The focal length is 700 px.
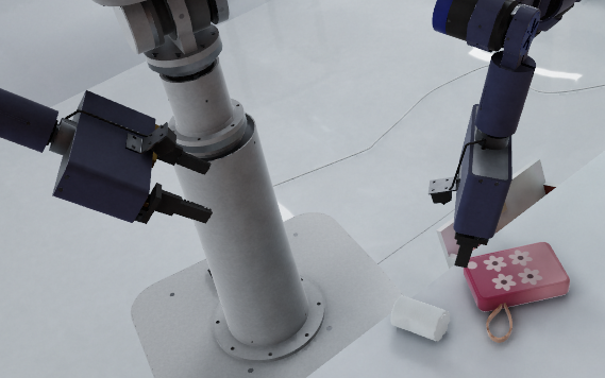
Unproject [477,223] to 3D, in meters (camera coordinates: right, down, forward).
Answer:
(0.196, 0.039, 0.775)

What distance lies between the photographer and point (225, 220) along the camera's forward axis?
1.250 meters

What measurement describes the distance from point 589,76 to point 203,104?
190.4cm

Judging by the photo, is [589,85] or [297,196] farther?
[589,85]

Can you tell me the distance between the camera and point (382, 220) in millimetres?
2176

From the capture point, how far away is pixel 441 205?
2180 mm

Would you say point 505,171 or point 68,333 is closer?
point 505,171

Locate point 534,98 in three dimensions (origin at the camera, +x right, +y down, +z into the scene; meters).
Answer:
(0.843, -0.330, 2.529)

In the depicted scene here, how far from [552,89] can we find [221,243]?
5.623 feet

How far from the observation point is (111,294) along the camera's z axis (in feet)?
7.009

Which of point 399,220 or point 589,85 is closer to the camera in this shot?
point 399,220

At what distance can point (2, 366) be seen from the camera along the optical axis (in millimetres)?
1989

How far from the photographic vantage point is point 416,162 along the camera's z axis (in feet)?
7.752

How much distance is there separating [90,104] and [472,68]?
222.1 centimetres

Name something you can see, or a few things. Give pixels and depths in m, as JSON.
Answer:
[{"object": "pink case", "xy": [500, 287], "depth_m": 0.952}]

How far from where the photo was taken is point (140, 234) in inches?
91.81

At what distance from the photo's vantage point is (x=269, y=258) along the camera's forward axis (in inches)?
52.62

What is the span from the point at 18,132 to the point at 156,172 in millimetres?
1911
